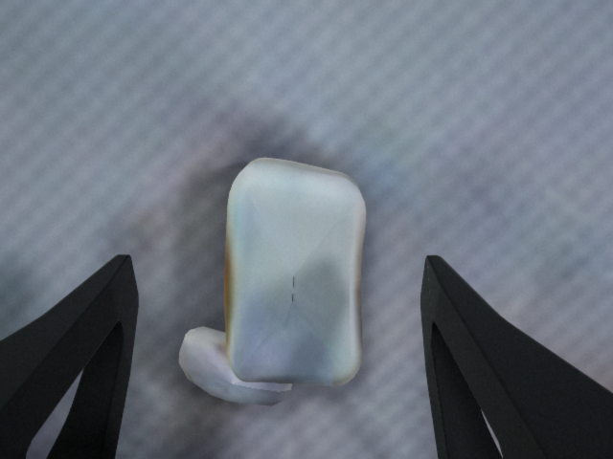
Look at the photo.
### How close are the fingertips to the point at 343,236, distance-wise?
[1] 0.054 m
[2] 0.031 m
2

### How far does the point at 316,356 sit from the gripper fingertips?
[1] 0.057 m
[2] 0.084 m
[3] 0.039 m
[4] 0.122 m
3

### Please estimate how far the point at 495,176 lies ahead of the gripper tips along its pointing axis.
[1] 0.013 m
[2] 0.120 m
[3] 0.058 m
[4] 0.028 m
3

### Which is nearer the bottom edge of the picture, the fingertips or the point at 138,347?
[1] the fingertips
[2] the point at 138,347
2

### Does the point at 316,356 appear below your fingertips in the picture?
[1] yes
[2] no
1

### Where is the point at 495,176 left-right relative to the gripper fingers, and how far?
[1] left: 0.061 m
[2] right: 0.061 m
2

